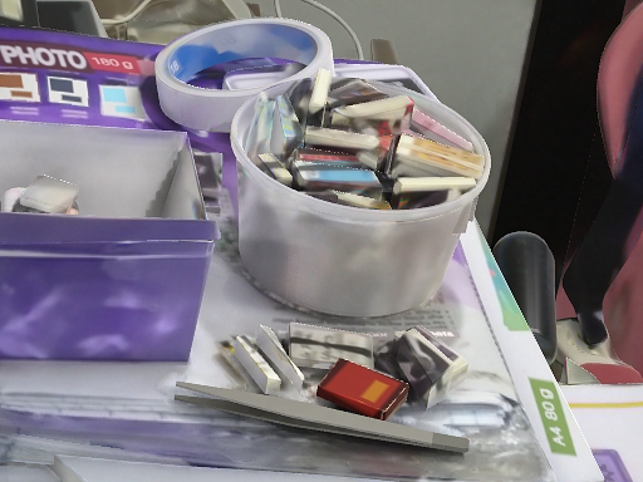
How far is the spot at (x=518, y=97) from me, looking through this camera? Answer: 7.5 feet
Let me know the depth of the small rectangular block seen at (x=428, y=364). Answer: 2.9 feet
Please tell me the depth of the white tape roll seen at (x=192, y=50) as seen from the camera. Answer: 3.5 feet
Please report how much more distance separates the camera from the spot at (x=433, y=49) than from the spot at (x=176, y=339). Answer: 4.5 feet
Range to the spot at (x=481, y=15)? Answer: 7.3 feet
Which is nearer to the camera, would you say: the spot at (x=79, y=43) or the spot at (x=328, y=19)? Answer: The spot at (x=79, y=43)
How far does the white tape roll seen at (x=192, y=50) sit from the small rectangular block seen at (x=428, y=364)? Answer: 0.9 feet
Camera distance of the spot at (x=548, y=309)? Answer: 4.1 feet
